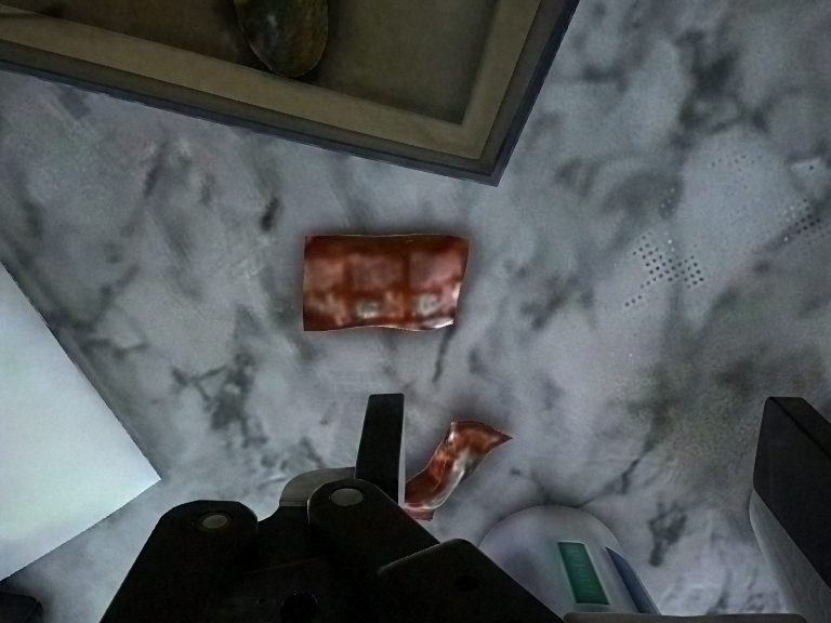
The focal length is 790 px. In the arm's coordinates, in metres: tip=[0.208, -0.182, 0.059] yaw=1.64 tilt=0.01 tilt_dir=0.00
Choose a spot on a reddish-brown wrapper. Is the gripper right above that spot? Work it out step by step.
Reddish-brown wrapper: at (419, 297)
Going straight down, the gripper lands at: (507, 257)
Error right in the picture ≈ -0.034 m
Error up in the picture ≈ -0.013 m
Picture right, in the arm's axes = (cos(yaw), sin(yaw)) = (cos(1.64), sin(1.64)) = (-0.069, 0.998)
Picture up, in the arm's axes = (-sin(yaw), cos(yaw)) = (-0.998, -0.069)
Move = error right · picture right + error up · picture up = -0.034 · (-0.069, 0.998) + (-0.013) · (-0.998, -0.069) = (0.015, -0.033) m
Goal = tip + move = (0.208, -0.182) + (0.015, -0.033) = (0.223, -0.215) m
Distance to move = √(0.015² + (-0.033)²) = 0.036 m
Lined up (within 0.02 m)? 0.036 ≥ 0.02, so no
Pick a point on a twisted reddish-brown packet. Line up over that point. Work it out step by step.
Twisted reddish-brown packet: at (443, 466)
Going straight down, the gripper lands at: (507, 257)
Error right in the picture ≈ -0.024 m
Error up in the picture ≈ -0.080 m
Picture right, in the arm's axes = (cos(yaw), sin(yaw)) = (cos(1.64), sin(1.64)) = (-0.069, 0.998)
Picture up, in the arm's axes = (-sin(yaw), cos(yaw)) = (-0.998, -0.069)
Move = error right · picture right + error up · picture up = -0.024 · (-0.069, 0.998) + (-0.080) · (-0.998, -0.069) = (0.081, -0.018) m
Goal = tip + move = (0.208, -0.182) + (0.081, -0.018) = (0.289, -0.200) m
Distance to move = √(0.081² + (-0.018)²) = 0.083 m
Lined up already (within 0.02 m)? 0.083 ≥ 0.02, so no
